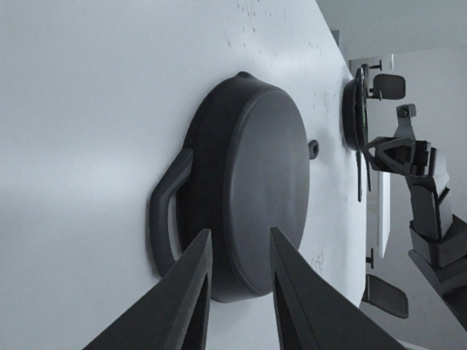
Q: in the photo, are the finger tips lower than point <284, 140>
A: Yes
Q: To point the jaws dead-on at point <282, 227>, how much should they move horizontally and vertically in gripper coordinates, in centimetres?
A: Right 4.1 centimetres, down 11.4 centimetres
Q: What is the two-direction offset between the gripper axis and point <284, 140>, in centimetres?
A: Right 4.5 centimetres, down 3.8 centimetres
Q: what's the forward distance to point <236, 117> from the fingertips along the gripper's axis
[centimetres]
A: 11.9 centimetres
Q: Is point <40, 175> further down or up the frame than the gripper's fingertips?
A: Up
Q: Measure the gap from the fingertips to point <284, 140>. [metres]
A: 0.183 metres
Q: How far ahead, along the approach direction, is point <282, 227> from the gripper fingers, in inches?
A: 5.2 inches
